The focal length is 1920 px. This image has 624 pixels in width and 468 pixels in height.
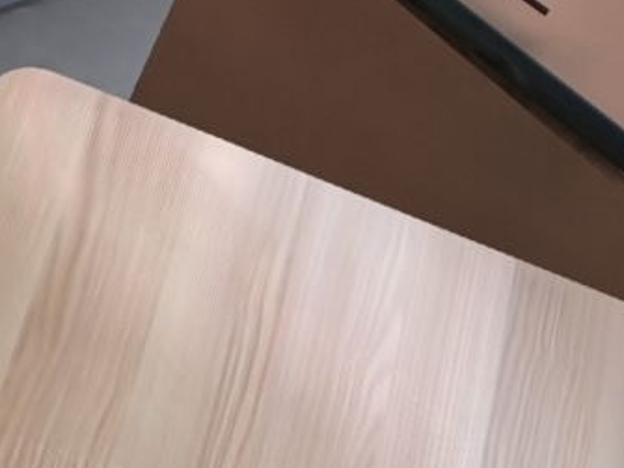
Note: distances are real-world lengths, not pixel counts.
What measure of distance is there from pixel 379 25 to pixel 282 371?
42.5 cm

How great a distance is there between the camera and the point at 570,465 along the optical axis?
1.350 m

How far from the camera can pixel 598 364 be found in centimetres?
140.5

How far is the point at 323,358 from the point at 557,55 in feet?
1.208

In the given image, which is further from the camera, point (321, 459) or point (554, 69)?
point (554, 69)

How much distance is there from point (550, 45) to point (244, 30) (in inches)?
12.39

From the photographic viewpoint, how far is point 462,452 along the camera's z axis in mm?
1323

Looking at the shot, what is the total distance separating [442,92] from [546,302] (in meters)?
0.274

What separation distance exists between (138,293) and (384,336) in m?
0.179

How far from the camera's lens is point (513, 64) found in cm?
154.0

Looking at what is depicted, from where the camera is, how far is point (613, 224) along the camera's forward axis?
1583mm

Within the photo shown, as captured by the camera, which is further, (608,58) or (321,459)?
(608,58)

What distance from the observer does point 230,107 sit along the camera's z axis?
1.793 metres

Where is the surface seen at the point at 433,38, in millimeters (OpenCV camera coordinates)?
(101, -163, 1595)

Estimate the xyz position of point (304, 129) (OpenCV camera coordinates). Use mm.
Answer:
(-7, -95, 1748)

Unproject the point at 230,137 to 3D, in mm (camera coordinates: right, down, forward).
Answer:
(-77, -91, 1816)

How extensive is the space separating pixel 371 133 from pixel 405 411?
1.413ft

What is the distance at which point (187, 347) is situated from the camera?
1288mm

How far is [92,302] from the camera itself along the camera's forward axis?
1280 mm

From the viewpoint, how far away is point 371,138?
1702 millimetres
